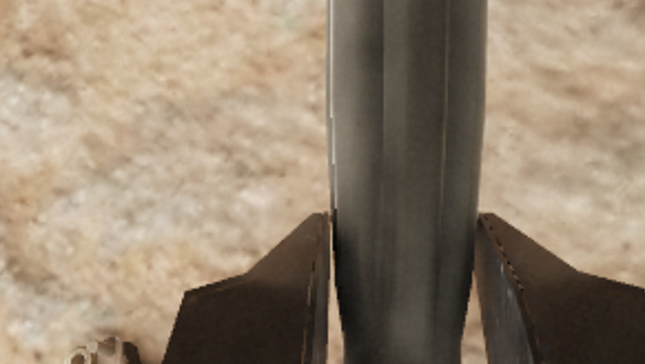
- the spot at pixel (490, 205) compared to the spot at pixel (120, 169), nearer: the spot at pixel (490, 205)
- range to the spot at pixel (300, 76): 32 cm
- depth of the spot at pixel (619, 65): 28 cm
